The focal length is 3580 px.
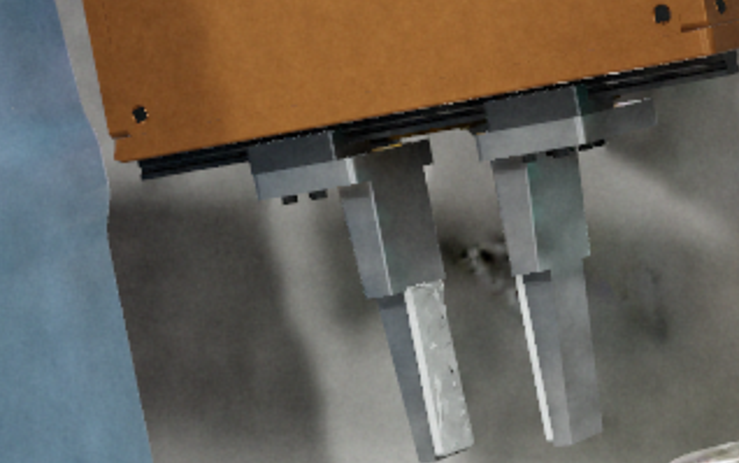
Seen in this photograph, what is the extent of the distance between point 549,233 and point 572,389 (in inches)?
1.40

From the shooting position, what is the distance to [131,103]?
83.0cm

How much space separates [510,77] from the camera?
2.560 ft

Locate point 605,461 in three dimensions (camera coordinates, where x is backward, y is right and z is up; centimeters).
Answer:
(-106.2, 7.0, -6.8)

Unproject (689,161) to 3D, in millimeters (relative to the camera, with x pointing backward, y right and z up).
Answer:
(-1044, 93, 20)

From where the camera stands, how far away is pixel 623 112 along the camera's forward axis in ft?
2.605

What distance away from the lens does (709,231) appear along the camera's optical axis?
1.044 m

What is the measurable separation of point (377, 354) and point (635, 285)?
83 mm

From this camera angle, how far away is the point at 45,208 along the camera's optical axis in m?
0.892

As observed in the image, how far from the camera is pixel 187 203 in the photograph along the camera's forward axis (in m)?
1.093

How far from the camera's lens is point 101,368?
918 millimetres

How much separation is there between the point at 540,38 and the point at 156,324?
1.141ft

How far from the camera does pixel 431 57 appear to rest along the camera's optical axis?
0.789 m

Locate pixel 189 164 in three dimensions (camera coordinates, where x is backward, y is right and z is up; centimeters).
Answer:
(-83.5, -4.2, 1.6)

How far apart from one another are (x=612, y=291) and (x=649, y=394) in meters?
0.032

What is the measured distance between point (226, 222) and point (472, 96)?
0.312 metres

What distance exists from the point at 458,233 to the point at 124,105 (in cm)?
25.2

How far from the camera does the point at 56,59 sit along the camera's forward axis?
93.1cm
